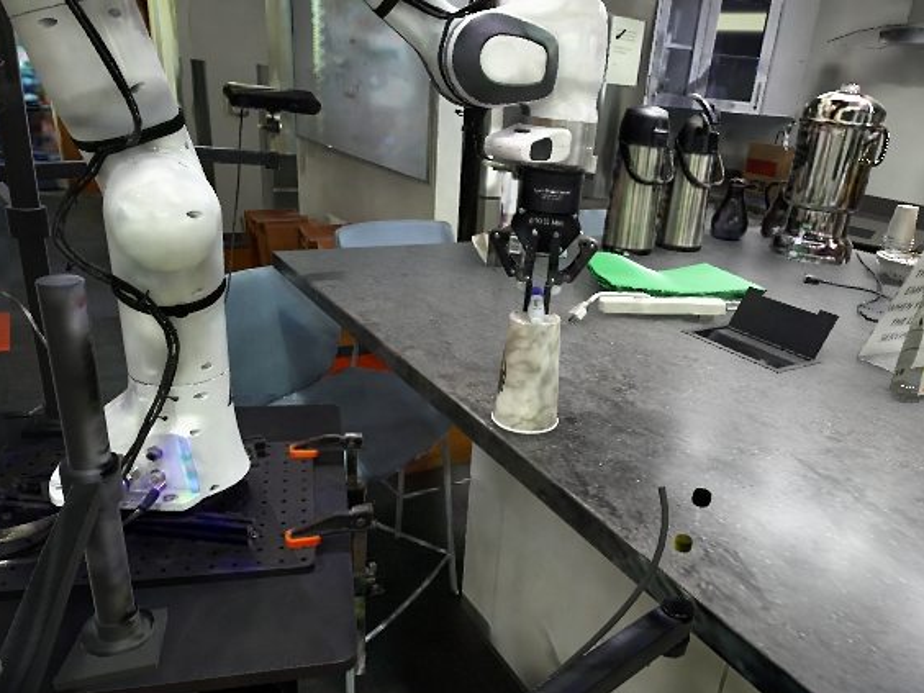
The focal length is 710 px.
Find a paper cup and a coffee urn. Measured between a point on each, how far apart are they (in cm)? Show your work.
Paper cup: at (515, 397), depth ≈ 91.4 cm
Coffee urn: at (841, 192), depth ≈ 197.4 cm
Difference in the image plane ≈ 107.9 cm
Depth difference = 197.4 - 91.4 = 106.0 cm
Distance = √(difference in the image plane² + depth difference²) = √(107.9² + 106.0²) = 151.3 cm
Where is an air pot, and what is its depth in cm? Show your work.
Location: (623, 233)
Edges: (629, 255), (653, 106)
Apparent size = √((653 - 629)² + (255 - 106)²) = 151 px
Physical size ≈ 38.2 cm
Depth = focal length × physical size / apparent size = 710 × 38.2 / 151 = 179.6 cm
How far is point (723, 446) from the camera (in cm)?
94.1
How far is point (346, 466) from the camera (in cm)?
106.3
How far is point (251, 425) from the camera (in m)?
1.138
